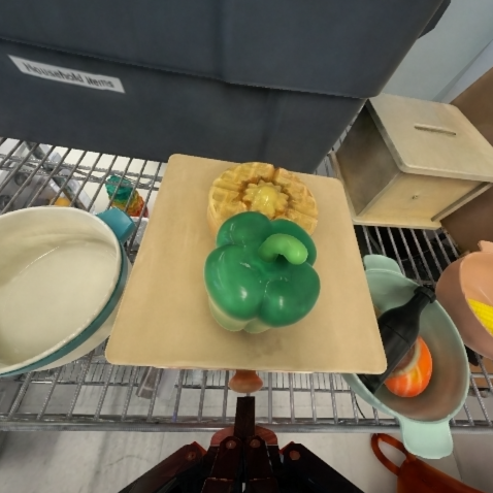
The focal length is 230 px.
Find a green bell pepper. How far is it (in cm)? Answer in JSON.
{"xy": [254, 282], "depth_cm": 7.8}
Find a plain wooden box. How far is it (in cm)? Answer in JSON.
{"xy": [409, 187], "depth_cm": 27.9}
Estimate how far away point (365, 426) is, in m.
0.197
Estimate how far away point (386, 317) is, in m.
0.203
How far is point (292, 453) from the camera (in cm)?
10.4
